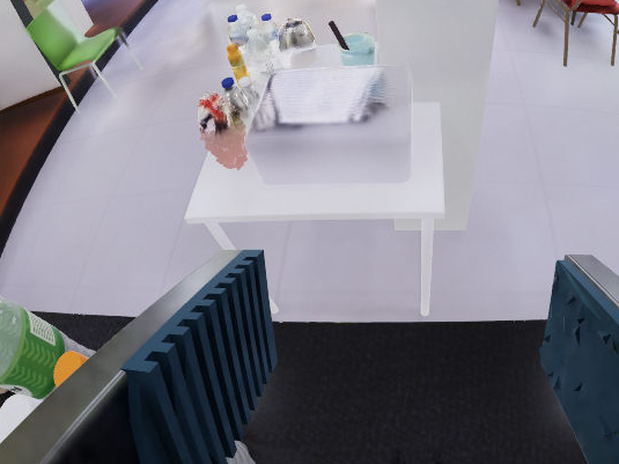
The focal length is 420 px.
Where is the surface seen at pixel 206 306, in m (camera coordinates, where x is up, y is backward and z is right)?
(-0.010, -0.056, -0.014)

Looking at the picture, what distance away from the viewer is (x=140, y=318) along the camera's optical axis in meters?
0.053

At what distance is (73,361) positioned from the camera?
0.788 feet

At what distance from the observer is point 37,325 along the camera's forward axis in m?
0.274

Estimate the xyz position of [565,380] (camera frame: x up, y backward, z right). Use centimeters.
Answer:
(-2.4, -5.6, 4.1)

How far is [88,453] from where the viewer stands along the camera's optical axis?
0.033m

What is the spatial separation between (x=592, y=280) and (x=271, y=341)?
59mm

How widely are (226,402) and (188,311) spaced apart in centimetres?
1.6

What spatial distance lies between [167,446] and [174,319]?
16 millimetres

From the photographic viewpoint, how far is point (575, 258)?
0.208 ft

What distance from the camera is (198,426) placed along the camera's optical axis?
1.94 inches

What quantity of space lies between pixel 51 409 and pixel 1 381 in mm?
299

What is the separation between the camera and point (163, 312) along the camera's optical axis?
0.055m

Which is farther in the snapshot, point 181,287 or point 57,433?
point 181,287

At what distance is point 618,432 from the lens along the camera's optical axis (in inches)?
1.47

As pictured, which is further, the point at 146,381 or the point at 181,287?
the point at 181,287

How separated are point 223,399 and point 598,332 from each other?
55 mm

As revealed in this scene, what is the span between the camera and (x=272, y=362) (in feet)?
0.265

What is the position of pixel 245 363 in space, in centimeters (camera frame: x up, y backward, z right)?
(-2.1, -6.7, -1.1)
